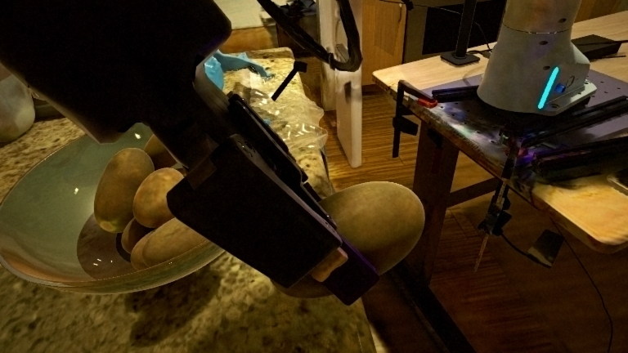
> farther from camera: the surface at 248,306 than the white panel located at 349,135? (Y/N)
N
> Quick sanity check: the surface at 394,279 more than 2000 mm out from the camera? (Y/N)
N
> How much larger is the depth of the surface at 442,220 than that of the surface at 316,181?
Roughly 574 mm farther from the camera.
> What's the distance to the surface at 577,304 from the camera position?
Estimated at 1306 mm.
> Report the depth value at the surface at 110,226.
It's about 423 mm away.
